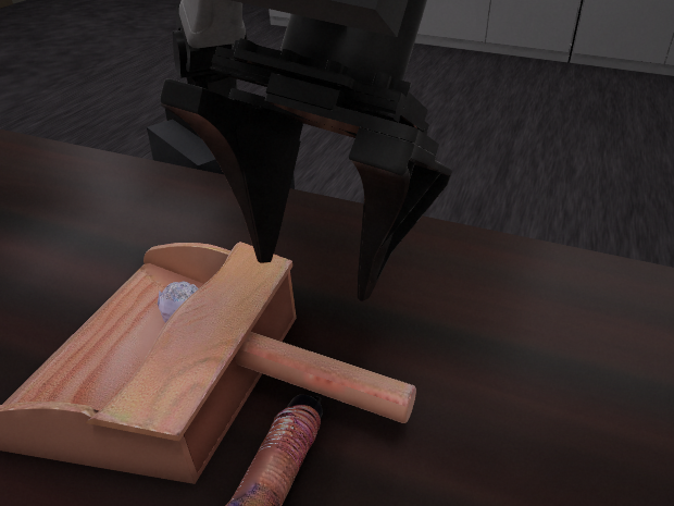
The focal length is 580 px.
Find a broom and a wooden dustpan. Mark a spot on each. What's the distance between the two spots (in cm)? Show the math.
Broom: pixel (261, 485), depth ≈ 33.1 cm
Wooden dustpan: pixel (138, 406), depth ≈ 33.4 cm
Difference in the image plane ≈ 8.4 cm
Depth difference = 33.4 − 33.1 = 0.3 cm
Total distance = √(difference in the image plane² + depth difference²) = √(8.4² + 0.3²) = 8.4 cm
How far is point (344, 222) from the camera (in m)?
0.599
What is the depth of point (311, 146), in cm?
227.9
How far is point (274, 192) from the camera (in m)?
0.305
